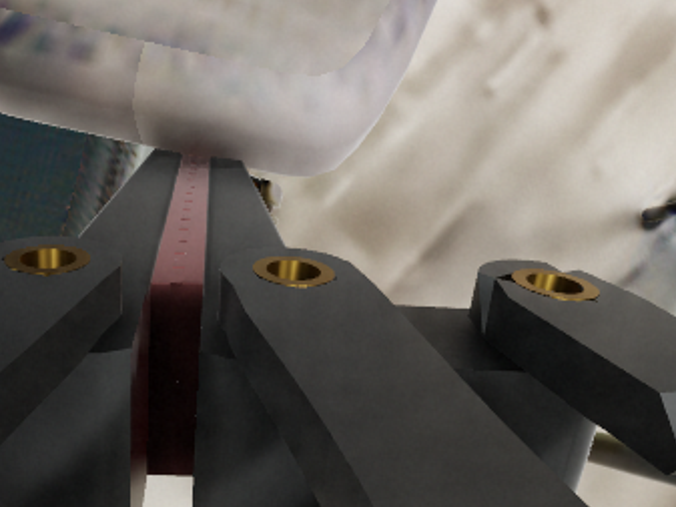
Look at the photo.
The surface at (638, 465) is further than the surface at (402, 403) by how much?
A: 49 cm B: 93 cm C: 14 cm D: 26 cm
A
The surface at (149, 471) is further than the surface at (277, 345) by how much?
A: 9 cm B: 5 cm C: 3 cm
C
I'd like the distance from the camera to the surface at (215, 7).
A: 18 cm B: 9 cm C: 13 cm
B
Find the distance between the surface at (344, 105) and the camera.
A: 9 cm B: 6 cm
A
